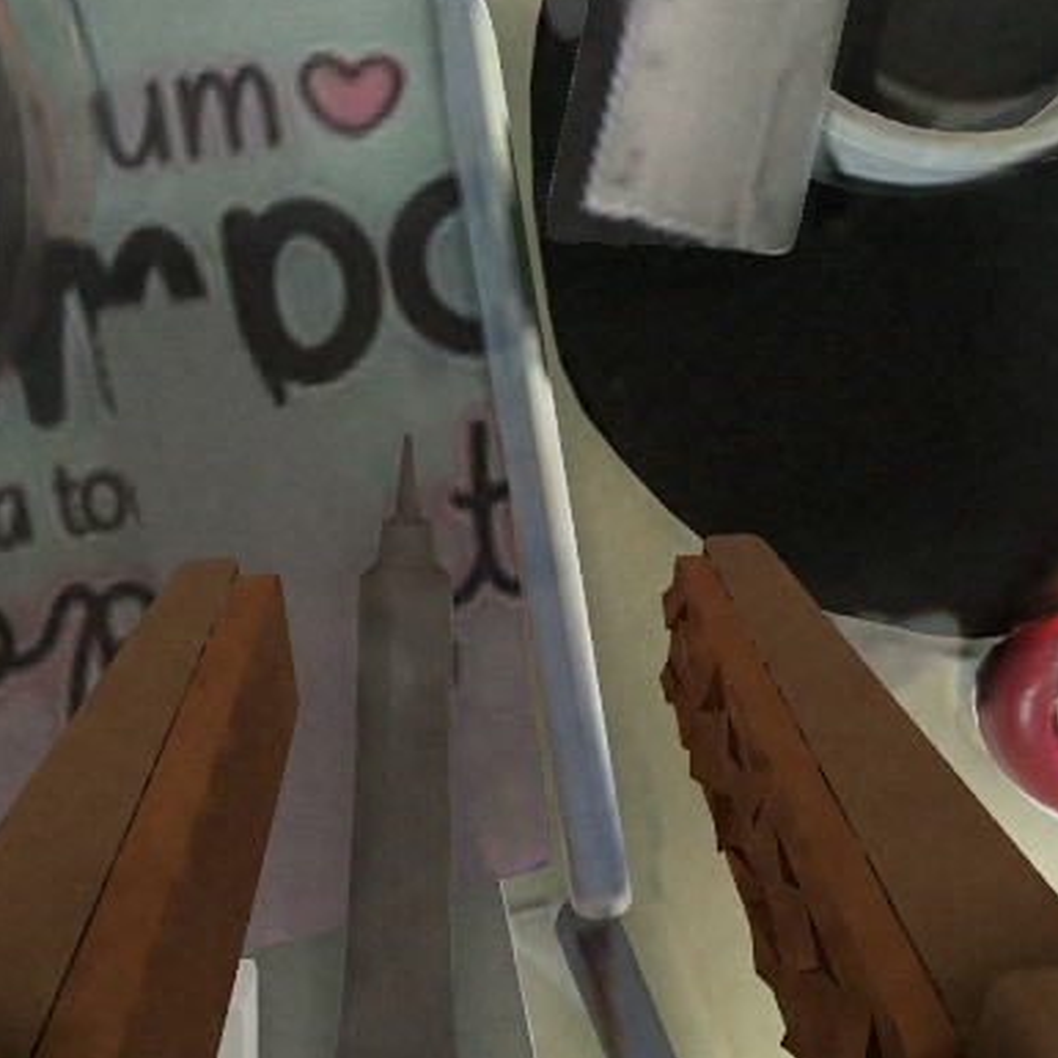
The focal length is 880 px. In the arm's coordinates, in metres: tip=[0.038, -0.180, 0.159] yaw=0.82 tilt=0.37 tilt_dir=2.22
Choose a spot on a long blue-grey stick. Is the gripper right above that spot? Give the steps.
Long blue-grey stick: at (534, 487)
Where the gripper would land: (438, 505)
Offset right in the image ≈ 0.016 m
Offset up in the image ≈ 0.003 m
Image right, in the arm's axes = (cos(yaw), sin(yaw)) = (cos(0.82), sin(0.82)) = (0.682, 0.731)
Image up, in the arm's axes = (-sin(yaw), cos(yaw)) = (-0.731, 0.682)
Move = offset right × image right + offset up × image up = 0.016 × (0.682, 0.731) + 0.003 × (-0.731, 0.682) = (0.009, 0.014) m
Target = tip + move = (0.038, -0.180) + (0.009, 0.014) = (0.047, -0.166) m
Distance to move = √(0.009² + 0.014²) = 0.017 m
Lined up (within 0.02 m)? 0.017 < 0.02, so yes
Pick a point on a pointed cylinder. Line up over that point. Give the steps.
Pointed cylinder: at (397, 812)
Where the gripper would land: (438, 505)
Offset right in the image ≈ -0.009 m
Offset up in the image ≈ -0.046 m
Image right, in the arm's axes = (cos(yaw), sin(yaw)) = (cos(0.82), sin(0.82)) = (0.682, 0.731)
Image up, in the arm's axes = (-sin(yaw), cos(yaw)) = (-0.731, 0.682)
Move = offset right × image right + offset up × image up = -0.009 × (0.682, 0.731) + (-0.046) × (-0.731, 0.682) = (0.027, -0.038) m
Target = tip + move = (0.038, -0.180) + (0.027, -0.038) = (0.065, -0.218) m
Distance to move = √(0.027² + (-0.038)²) = 0.047 m
Lined up before the move (within 0.02 m)? 0.047 ≥ 0.02, so no
